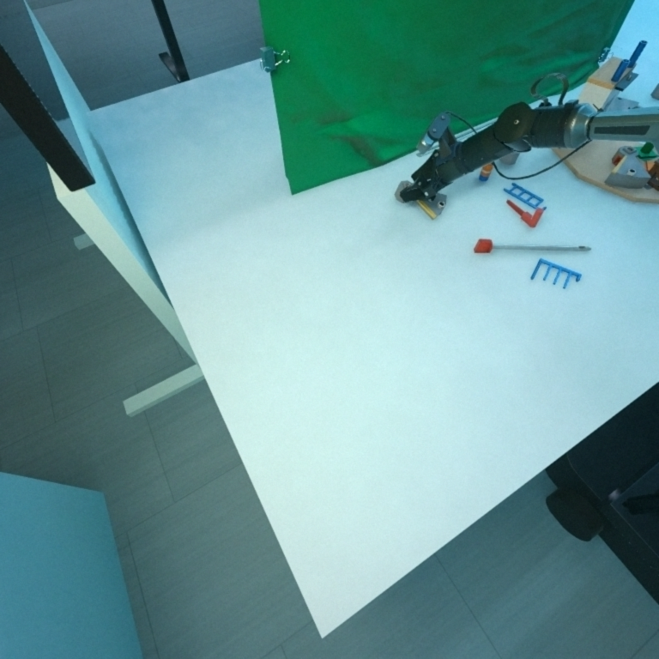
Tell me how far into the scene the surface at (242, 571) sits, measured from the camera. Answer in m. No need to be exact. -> 1.08 meters
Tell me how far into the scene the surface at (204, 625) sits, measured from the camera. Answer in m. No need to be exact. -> 1.02 meters
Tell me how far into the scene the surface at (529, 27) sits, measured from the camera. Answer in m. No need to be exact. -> 0.82 meters
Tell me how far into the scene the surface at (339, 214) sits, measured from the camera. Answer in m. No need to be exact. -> 0.79 meters
